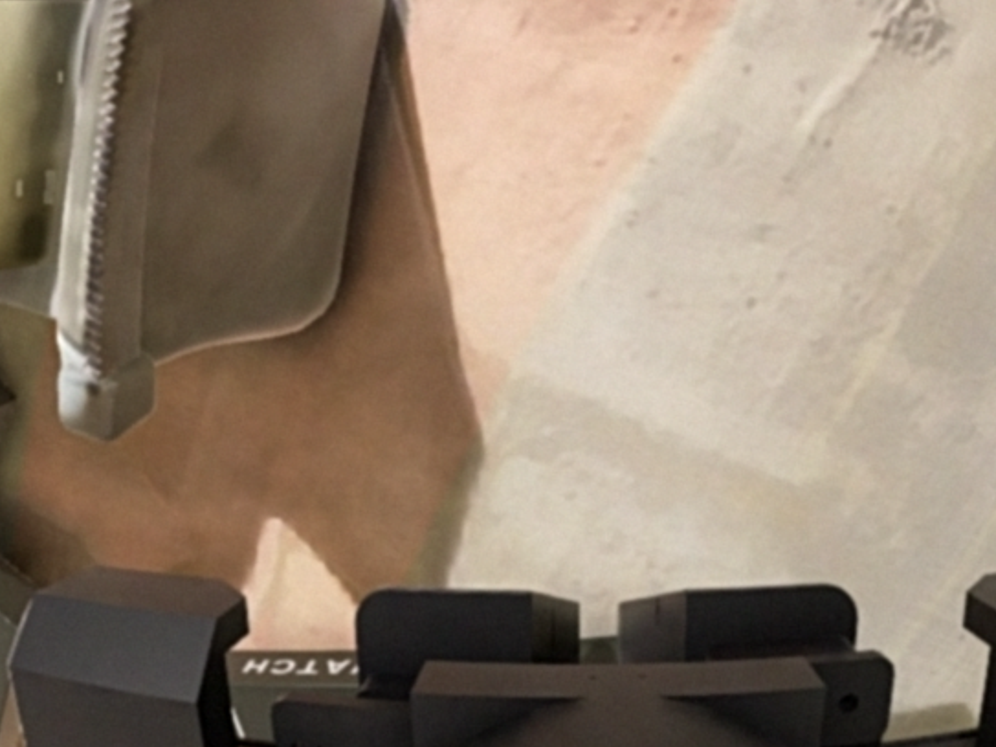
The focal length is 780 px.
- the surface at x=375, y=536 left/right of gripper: left
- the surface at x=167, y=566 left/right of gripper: left
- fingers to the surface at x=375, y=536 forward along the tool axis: 28mm
